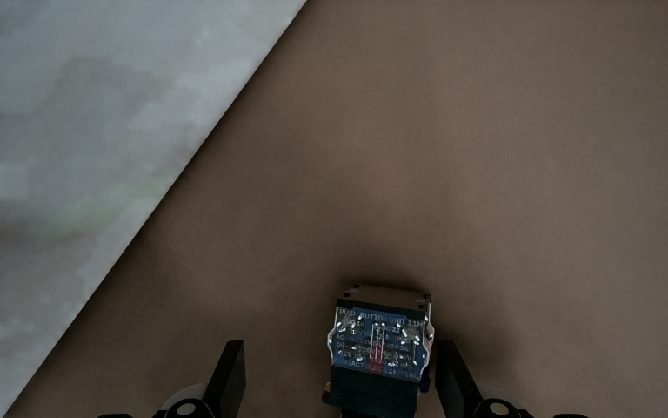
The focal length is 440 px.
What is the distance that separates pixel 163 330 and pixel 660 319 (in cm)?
21.4

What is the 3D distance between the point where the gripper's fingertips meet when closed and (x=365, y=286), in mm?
27

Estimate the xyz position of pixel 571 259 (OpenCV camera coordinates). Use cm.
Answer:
(8.9, 1.9, 16.4)

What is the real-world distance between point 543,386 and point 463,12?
0.15 metres

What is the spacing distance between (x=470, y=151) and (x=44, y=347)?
8.82 inches

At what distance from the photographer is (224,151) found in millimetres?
202

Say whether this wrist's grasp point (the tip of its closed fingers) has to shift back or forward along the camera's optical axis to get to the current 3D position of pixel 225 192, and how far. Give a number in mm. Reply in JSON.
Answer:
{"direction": "forward", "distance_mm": 22}

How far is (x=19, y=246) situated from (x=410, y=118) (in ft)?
0.48

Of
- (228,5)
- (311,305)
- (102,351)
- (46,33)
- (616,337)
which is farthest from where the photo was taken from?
(102,351)

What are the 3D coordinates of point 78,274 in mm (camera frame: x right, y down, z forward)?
(-111, 29, 191)

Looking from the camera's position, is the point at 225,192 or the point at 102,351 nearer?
the point at 225,192

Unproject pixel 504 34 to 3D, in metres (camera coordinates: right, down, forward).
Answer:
(0.064, -0.065, 0.163)

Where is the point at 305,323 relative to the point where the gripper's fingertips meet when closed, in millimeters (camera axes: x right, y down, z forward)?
(-15, -6, 17)

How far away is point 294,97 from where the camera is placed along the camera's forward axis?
0.621 ft

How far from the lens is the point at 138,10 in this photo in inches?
4.40

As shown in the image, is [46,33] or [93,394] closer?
[46,33]

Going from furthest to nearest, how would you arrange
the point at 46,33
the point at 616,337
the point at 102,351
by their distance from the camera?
the point at 102,351 > the point at 616,337 > the point at 46,33

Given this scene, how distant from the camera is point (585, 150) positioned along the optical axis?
15.9cm

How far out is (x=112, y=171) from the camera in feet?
0.51

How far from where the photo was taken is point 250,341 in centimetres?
20.8

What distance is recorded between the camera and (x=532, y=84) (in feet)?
0.53

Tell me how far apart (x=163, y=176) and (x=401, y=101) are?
104 millimetres

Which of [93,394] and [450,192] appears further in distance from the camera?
[93,394]

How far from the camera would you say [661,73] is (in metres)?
0.15

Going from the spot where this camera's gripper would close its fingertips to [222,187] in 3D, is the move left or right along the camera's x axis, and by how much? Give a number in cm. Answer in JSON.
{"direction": "left", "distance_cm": 5.5}

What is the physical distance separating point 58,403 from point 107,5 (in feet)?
0.78

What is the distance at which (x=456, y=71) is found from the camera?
169mm
